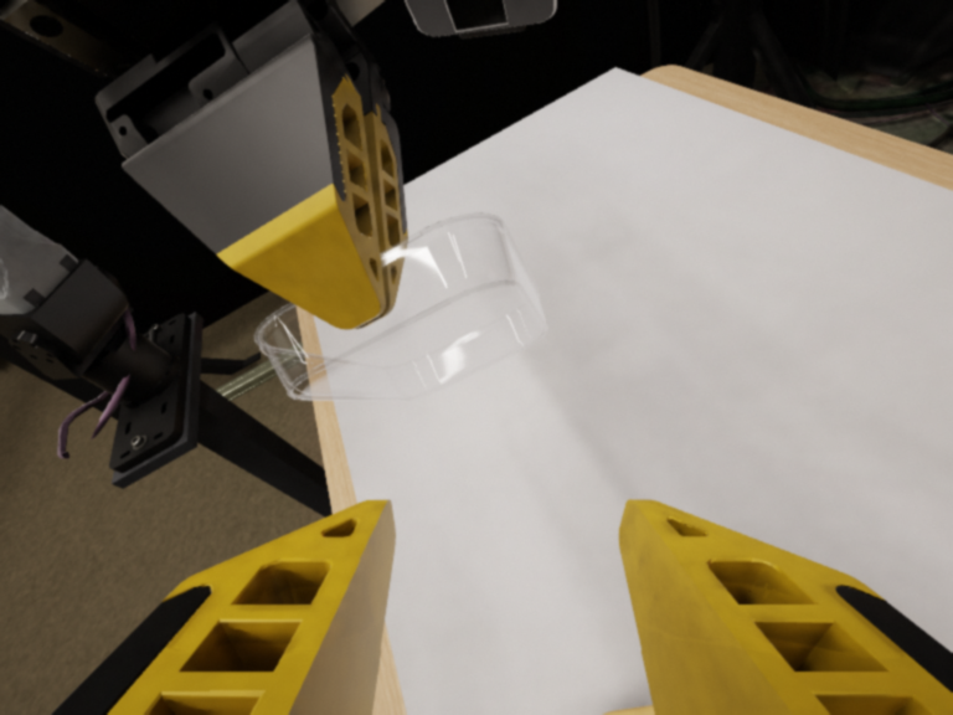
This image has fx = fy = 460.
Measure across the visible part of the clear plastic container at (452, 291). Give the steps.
Real span ≈ 9.2 cm
Opposite edges: (283, 385), (526, 263)
Span in pixels = √((526 − 283)² + (385 − 263)²) = 272 px
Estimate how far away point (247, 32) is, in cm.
11.2
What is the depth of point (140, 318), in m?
1.388
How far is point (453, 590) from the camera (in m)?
0.286
